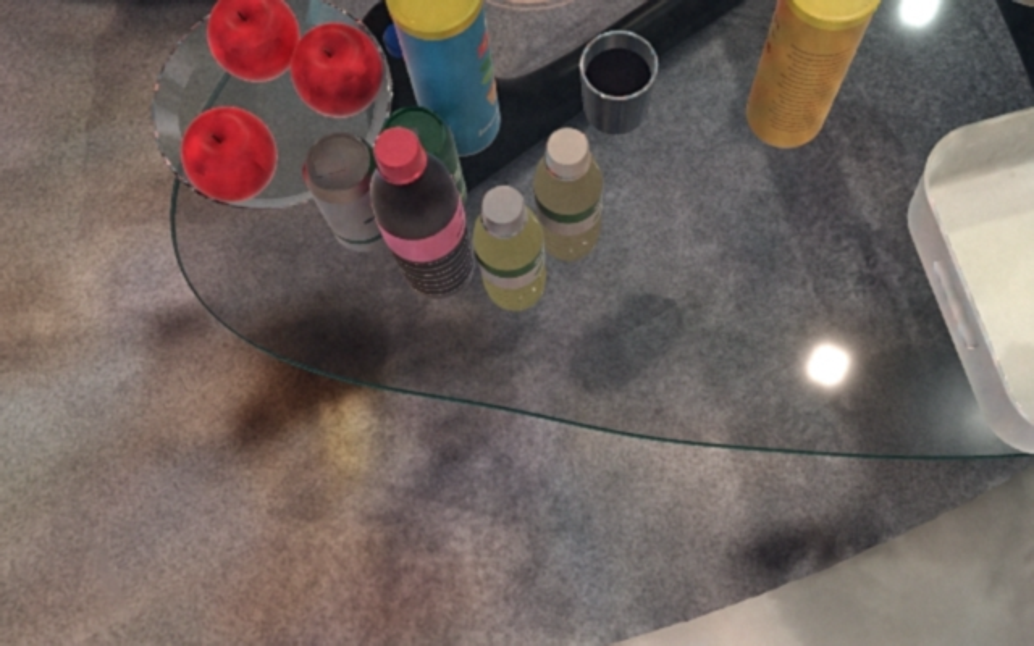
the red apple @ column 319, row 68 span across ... 7 centimeters.
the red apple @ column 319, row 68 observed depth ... 90 centimeters.
